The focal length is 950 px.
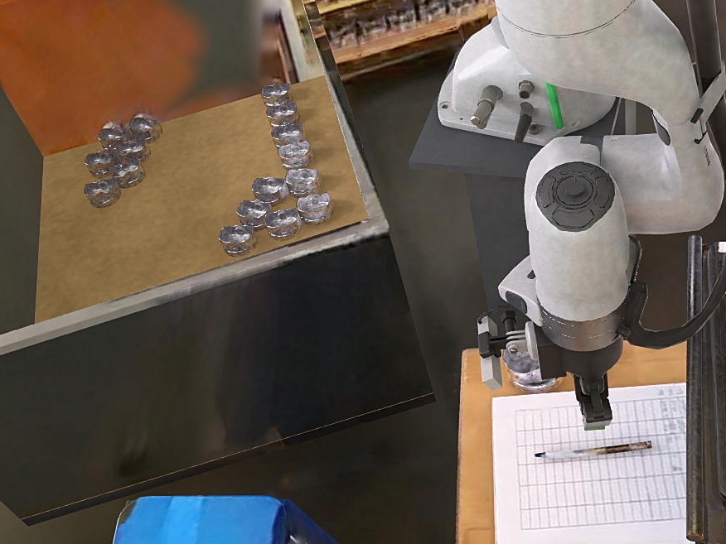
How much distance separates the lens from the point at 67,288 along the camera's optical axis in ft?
7.114

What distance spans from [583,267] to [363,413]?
3.284ft

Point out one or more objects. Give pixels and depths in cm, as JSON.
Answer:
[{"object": "piston", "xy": [321, 212], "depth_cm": 212.7}, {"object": "pen", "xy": [585, 451], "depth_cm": 111.5}]

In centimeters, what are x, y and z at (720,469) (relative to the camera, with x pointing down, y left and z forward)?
(18.5, -33.3, 86.6)

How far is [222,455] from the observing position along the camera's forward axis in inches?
69.38

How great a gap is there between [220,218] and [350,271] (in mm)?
799

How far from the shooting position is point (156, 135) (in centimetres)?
247.4

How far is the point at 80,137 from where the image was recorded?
251.4 centimetres

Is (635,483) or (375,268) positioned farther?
(375,268)

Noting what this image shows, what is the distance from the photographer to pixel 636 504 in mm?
1065

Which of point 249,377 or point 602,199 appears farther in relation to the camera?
point 249,377

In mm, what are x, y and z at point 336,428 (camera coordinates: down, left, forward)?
(293, 50, 1777)

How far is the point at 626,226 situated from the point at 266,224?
4.487 feet

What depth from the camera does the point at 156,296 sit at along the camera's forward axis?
4.720 feet

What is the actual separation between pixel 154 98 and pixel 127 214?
35.8 centimetres

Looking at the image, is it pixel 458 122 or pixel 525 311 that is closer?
pixel 525 311

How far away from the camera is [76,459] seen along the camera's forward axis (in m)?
1.681

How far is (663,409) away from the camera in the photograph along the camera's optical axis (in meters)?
1.139
